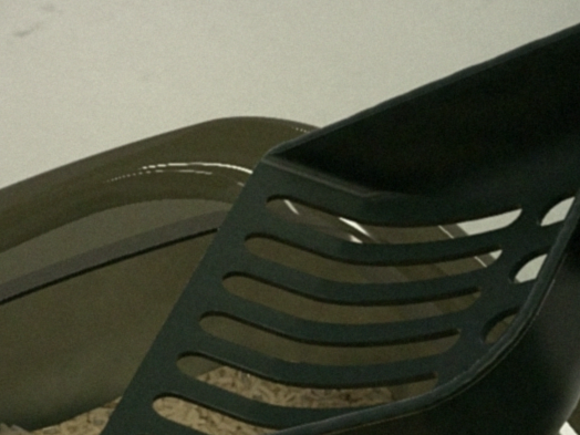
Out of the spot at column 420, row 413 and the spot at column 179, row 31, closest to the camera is the spot at column 420, row 413.
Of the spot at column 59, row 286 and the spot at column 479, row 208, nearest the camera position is the spot at column 479, row 208.
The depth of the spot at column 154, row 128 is 853mm.
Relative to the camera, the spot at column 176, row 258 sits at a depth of 723mm.
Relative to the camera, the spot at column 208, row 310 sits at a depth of 591mm.
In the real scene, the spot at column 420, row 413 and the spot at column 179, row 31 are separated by 399mm, point to point.
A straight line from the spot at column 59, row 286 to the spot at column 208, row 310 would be 129mm long.
